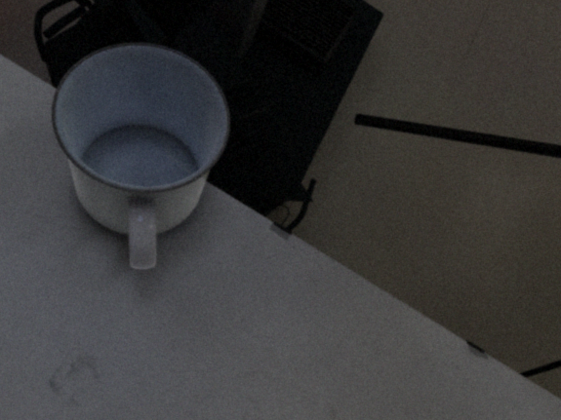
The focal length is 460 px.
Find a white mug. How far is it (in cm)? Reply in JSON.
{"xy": [175, 121], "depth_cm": 37.3}
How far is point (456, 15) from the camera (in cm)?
132.8
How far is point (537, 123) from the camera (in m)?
1.26
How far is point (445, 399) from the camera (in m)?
0.38
